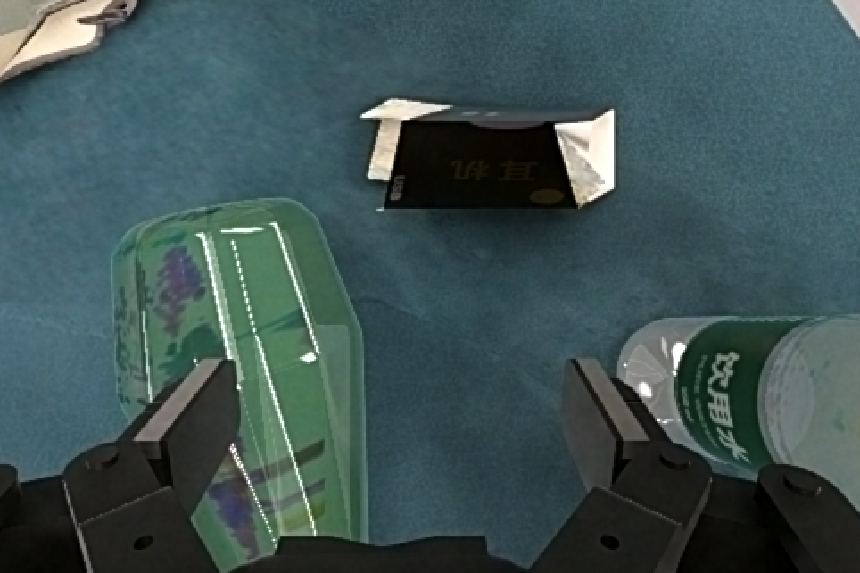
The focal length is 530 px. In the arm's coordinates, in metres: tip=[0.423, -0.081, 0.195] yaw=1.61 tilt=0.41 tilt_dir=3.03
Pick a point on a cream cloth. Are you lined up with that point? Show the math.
Cream cloth: at (16, 18)
Going straight down, the gripper lands at: (395, 352)
Gap right in the picture ≈ -0.198 m
Gap up in the picture ≈ 0.172 m
Picture right, in the arm's axes = (cos(yaw), sin(yaw)) = (cos(1.61), sin(1.61)) = (-0.039, 0.999)
Picture up, in the arm's axes = (-sin(yaw), cos(yaw)) = (-0.999, -0.039)
Move = gap right * picture right + gap up * picture up = -0.198 * (-0.039, 0.999) + 0.172 * (-0.999, -0.039) = (-0.164, -0.205) m
Goal = tip + move = (0.423, -0.081) + (-0.164, -0.205) = (0.259, -0.286) m
Length of the move = sqrt((-0.164)^2 + (-0.205)^2) = 0.263 m
Lined up (within 0.02 m)? 0.263 >= 0.02, so no
